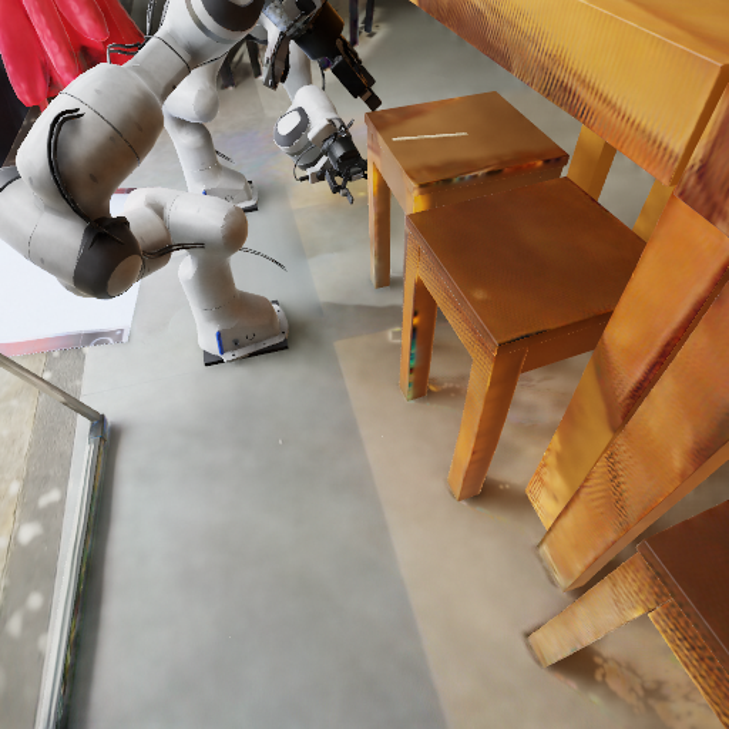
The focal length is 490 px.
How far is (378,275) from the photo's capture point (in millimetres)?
1298

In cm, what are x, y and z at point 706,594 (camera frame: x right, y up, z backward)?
(29.1, -19.6, -41.7)

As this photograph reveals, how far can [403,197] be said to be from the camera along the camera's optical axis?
90.7 cm

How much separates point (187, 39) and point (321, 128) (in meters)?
0.511

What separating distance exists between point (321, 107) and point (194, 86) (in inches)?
13.51

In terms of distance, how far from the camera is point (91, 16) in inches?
62.09

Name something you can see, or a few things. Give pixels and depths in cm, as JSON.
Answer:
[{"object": "wooden stool", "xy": [530, 272], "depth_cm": 67.6}]

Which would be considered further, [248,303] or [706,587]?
[248,303]

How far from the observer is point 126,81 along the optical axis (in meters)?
0.591

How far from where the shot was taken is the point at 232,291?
1.103 metres

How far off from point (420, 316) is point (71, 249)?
54.9cm

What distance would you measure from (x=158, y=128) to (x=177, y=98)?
2.632 feet

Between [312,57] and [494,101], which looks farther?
[494,101]

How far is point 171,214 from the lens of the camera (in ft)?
3.024

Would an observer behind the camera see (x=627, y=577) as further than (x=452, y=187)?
No

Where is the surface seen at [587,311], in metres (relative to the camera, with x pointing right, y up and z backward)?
(0.285, 0.068, -0.626)

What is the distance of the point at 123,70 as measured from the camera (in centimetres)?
60.4

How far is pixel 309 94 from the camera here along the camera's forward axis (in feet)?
4.133
